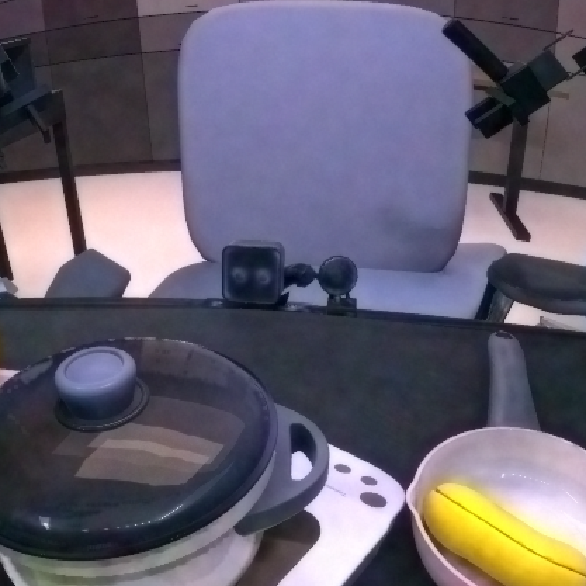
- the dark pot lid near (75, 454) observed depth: 17 centimeters
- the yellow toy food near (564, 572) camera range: 22 centimeters
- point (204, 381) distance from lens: 21 centimeters
